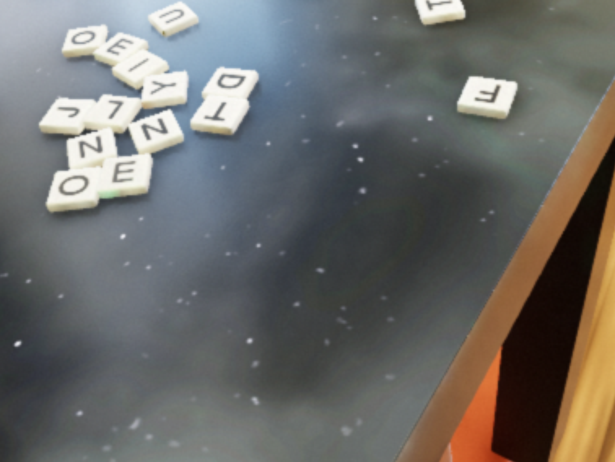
What's the distance to the point at [490, 243] from the camera position? Use inches.
9.6
What distance separates the point at [448, 456] from the camera? Use inches.
20.4
Given 8 inches, is the point at [288, 147] nearer the camera than that?
Nope.
How far off is the point at [161, 165] from whoever took this picture? Use inches.
11.4
